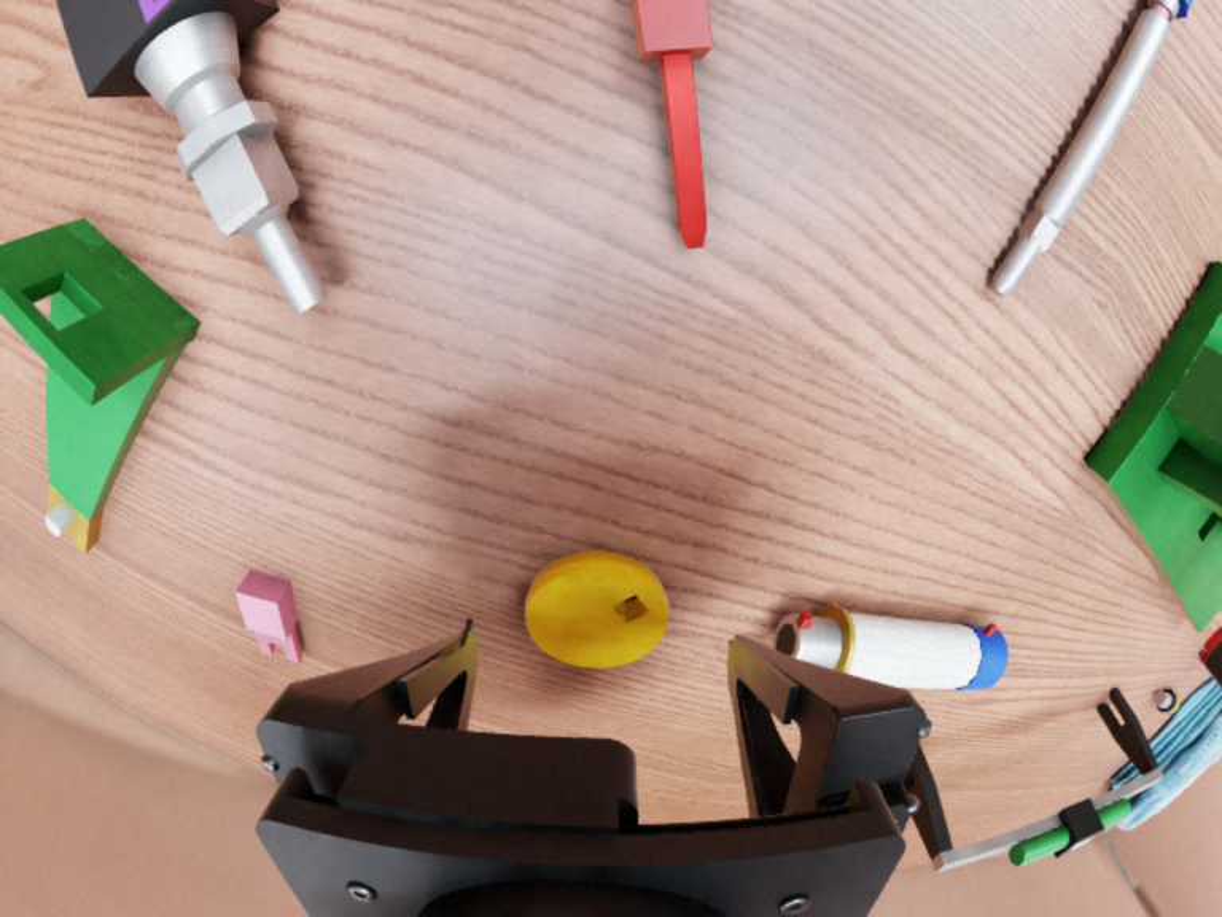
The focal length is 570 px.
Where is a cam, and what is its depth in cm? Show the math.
Location: (578, 634)
Endpoints: (525, 609), (667, 609)
Size in the image = 667 - 525 = 142 px
Real size: about 5.0 cm
Distance from the camera = focal length * real size / size in the image = 570 * 5.0 / 142 = 20.1 cm
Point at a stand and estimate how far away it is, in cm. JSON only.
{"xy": [115, 304], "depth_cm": 12.0}
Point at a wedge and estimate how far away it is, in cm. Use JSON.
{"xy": [681, 23], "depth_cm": 10.0}
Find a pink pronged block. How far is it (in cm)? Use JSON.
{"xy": [264, 596], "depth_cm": 18.9}
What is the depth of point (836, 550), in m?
0.194
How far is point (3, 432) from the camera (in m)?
0.163
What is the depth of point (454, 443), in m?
0.171
